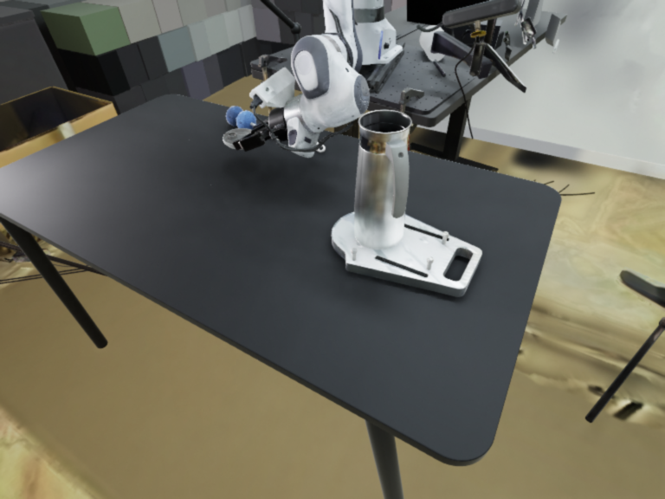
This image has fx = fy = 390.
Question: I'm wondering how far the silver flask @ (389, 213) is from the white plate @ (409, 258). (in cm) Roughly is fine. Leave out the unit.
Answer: 10

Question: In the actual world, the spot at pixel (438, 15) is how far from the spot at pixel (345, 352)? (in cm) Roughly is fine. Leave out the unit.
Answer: 150

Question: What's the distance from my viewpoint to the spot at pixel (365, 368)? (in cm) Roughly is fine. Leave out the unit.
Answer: 58

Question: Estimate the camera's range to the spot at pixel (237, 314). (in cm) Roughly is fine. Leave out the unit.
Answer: 66

